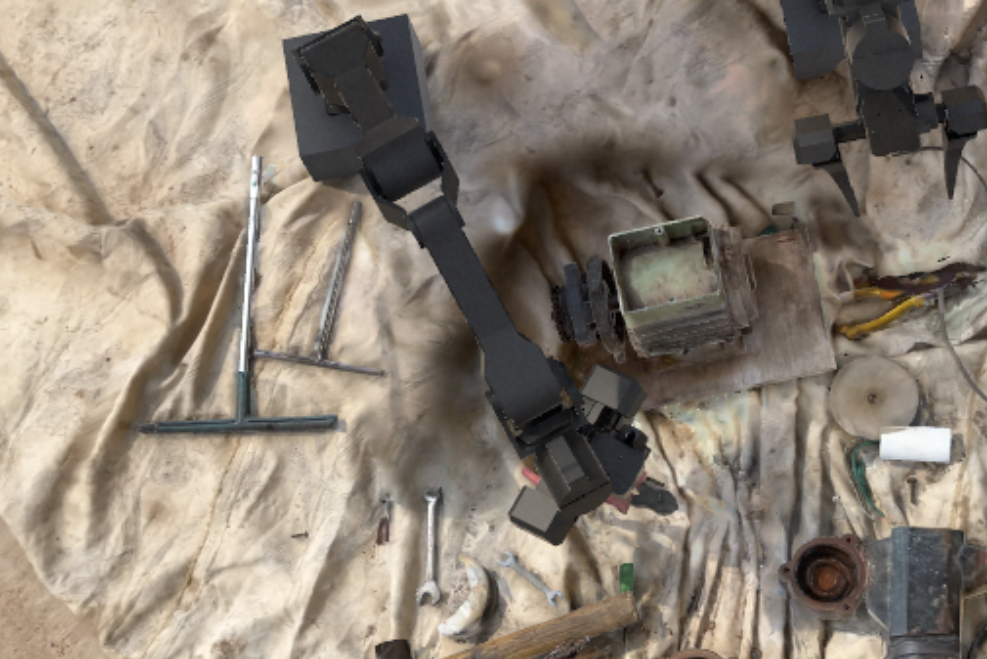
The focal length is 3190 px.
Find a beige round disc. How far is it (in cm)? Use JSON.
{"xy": [860, 380], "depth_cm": 337.5}
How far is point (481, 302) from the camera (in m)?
3.059
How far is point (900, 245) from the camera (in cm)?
341.1
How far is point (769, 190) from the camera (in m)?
3.450
